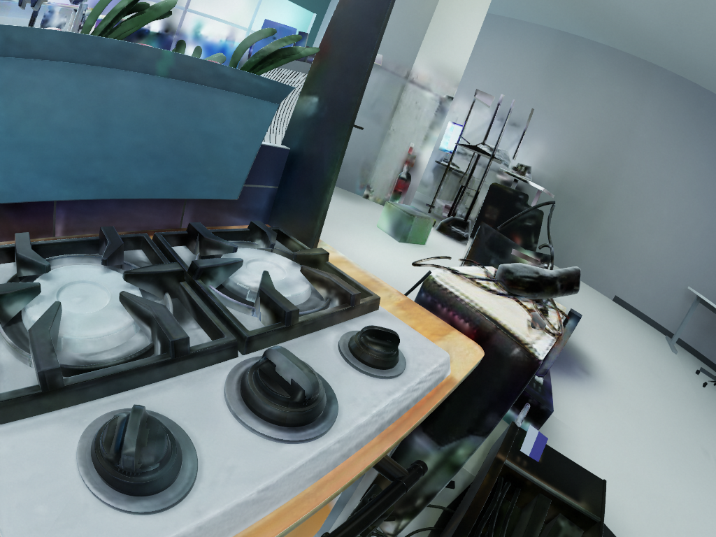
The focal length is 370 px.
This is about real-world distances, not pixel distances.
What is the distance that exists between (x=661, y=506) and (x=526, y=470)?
833 millimetres

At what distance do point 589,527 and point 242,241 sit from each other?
1083 millimetres

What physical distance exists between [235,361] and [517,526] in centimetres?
93.0

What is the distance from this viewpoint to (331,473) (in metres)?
0.159

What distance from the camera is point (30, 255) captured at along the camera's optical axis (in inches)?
6.06

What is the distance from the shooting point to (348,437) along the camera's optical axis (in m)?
0.171

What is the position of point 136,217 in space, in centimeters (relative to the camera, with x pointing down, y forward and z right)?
(-4.6, 29.3, -20.2)

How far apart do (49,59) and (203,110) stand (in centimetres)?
13.0

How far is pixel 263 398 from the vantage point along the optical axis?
0.514 feet

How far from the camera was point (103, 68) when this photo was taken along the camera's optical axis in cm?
17.5

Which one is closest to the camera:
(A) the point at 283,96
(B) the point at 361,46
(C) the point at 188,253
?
(C) the point at 188,253

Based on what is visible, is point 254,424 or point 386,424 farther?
point 386,424

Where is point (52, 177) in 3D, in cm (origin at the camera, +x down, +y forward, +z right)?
(-6.3, 18.9, -21.3)

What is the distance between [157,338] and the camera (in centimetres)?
16.1

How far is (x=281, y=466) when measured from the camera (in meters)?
0.138

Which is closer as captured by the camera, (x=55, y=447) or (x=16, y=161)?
(x=55, y=447)

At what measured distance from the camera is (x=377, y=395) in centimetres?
20.4
